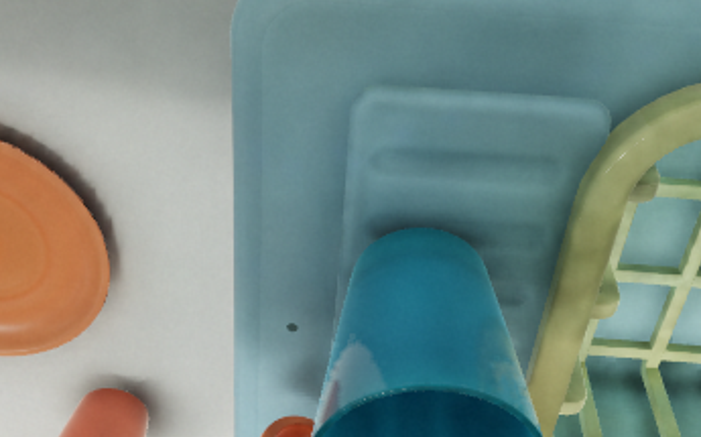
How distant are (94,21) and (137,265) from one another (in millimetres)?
94

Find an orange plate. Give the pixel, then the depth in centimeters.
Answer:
(27, 273), 30.7 centimeters

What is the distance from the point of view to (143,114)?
274 millimetres

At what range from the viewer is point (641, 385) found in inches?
10.70

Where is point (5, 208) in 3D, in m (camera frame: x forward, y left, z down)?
(0.293, 0.123, -0.003)

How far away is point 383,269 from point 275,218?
0.096ft

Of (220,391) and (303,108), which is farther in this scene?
(220,391)

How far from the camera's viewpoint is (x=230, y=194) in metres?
0.29

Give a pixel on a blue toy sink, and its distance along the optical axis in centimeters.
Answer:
(490, 153), 16.2 centimeters

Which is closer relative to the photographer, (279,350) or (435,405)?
(435,405)

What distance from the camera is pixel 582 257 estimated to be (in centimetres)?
16.7

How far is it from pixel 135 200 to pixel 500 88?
17.4 cm

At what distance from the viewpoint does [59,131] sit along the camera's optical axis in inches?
10.99

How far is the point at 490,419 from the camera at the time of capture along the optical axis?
0.515 ft

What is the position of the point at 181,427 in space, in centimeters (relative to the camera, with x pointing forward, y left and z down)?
(35.6, 7.5, 9.3)

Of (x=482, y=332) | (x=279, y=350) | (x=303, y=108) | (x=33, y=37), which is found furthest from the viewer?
(x=33, y=37)

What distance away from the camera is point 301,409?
0.21 meters

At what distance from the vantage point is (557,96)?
157 millimetres

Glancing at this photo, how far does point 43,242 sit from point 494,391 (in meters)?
0.22
